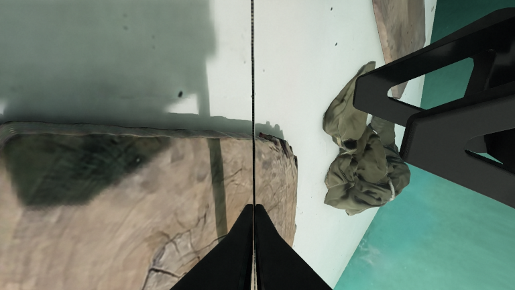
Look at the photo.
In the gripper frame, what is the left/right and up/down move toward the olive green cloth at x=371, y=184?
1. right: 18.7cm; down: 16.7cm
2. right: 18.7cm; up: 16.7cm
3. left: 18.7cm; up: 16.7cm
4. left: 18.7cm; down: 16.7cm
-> 1
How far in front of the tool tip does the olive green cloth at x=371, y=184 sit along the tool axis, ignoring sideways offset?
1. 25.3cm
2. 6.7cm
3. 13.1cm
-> 1
